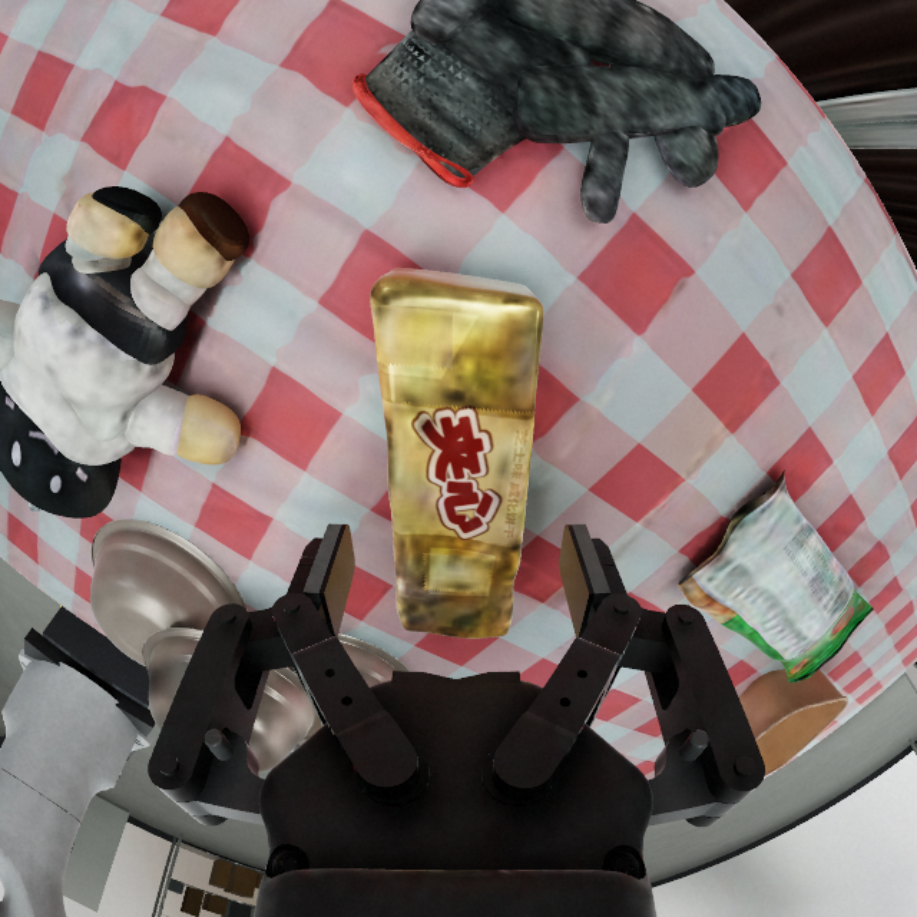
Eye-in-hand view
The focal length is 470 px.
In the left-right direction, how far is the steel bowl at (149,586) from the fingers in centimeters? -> left: 18.4 cm
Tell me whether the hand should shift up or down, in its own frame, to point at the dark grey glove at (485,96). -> up
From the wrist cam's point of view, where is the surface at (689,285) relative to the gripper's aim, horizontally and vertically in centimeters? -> right: 10.5 cm, up: 8.7 cm
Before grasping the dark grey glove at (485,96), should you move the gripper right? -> yes
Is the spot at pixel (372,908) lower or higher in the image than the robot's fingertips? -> lower
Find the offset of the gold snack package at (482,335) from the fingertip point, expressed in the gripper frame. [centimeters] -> right: 0.9 cm, up: 6.9 cm, forward: 2.2 cm
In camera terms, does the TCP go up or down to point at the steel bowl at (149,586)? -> down
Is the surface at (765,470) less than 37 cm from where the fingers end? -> yes
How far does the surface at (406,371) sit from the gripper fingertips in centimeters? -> 6.3 cm
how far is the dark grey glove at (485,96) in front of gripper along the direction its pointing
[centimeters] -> 5.2 cm
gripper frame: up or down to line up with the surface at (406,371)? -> up
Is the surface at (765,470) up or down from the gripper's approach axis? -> down
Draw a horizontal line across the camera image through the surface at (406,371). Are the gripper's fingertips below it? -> yes
